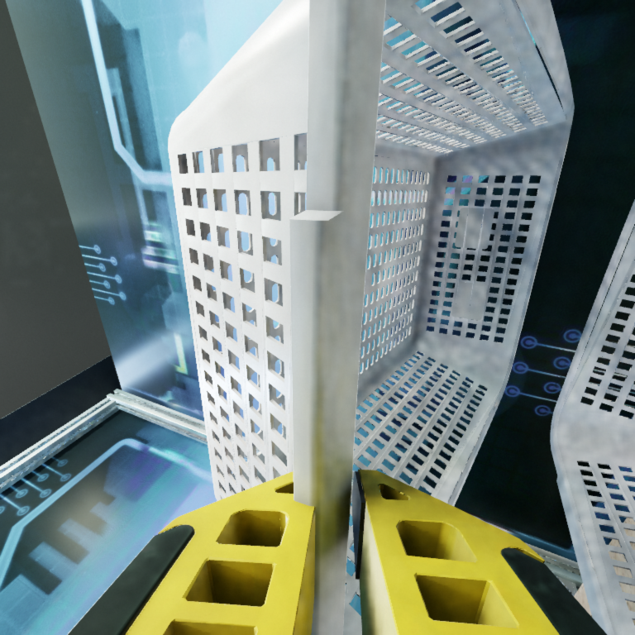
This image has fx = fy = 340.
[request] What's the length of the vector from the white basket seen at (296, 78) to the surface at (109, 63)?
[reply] Roughly 607 mm.
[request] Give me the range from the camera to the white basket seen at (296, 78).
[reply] Roughly 62 mm.
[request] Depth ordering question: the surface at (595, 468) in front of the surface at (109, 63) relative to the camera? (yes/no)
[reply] Yes.
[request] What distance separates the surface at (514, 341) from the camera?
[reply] Roughly 352 mm.
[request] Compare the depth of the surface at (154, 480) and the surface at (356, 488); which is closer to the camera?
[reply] The surface at (356, 488).
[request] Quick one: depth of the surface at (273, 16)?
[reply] Roughly 69 mm.
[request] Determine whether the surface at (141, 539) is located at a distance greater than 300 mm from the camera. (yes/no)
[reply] Yes.
